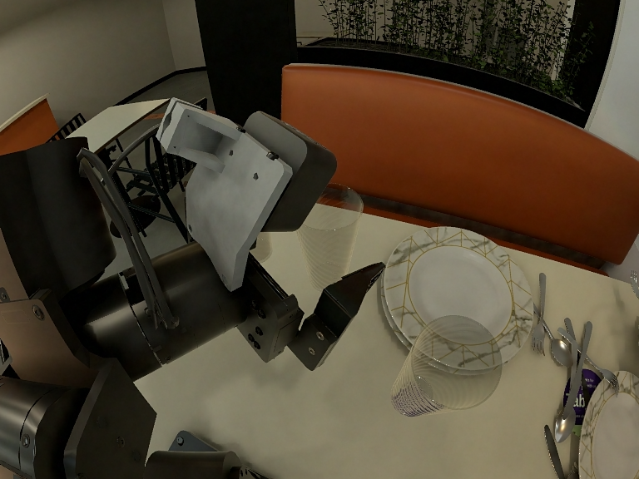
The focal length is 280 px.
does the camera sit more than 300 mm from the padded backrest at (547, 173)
Yes
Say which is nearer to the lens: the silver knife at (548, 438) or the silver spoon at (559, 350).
The nearer one is the silver knife.
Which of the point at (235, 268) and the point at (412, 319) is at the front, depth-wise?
The point at (235, 268).
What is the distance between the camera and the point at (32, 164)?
It's roughly 61 mm from the lens.
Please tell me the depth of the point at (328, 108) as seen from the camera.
Its depth is about 790 mm.
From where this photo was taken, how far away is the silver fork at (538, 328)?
338 mm from the camera.
